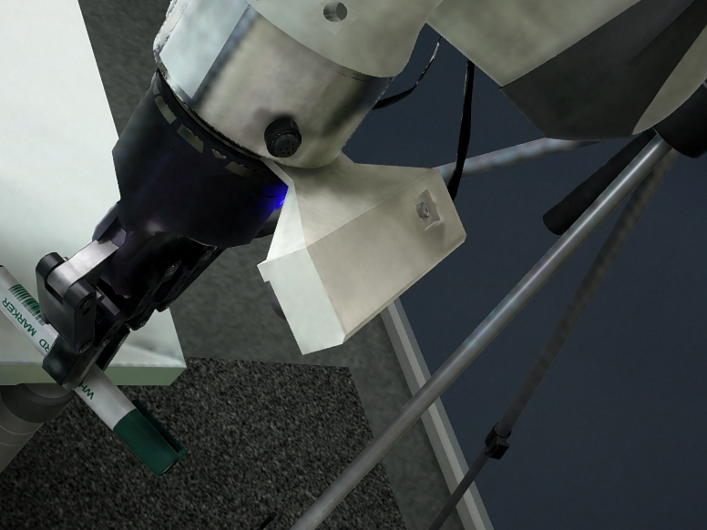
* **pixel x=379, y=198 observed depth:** 35.9 cm
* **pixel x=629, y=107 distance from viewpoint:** 35.5 cm
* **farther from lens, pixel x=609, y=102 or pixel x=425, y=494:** pixel x=425, y=494
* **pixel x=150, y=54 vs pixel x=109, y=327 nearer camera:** pixel x=109, y=327
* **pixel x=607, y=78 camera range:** 34.3 cm
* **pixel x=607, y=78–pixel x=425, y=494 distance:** 144.5 cm
